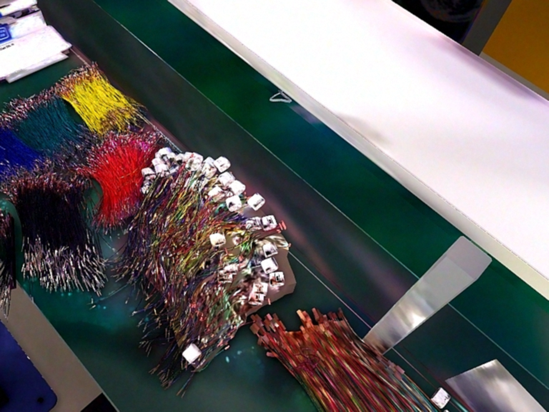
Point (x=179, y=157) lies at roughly 107.8 cm from the camera.
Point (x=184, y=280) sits 95.4 cm from the camera.
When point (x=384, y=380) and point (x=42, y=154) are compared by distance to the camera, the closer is point (x=384, y=380).
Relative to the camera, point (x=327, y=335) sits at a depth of 93.4 cm.
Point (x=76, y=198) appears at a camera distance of 104.3 cm.
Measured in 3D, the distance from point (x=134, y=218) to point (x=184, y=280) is 17.5 cm.
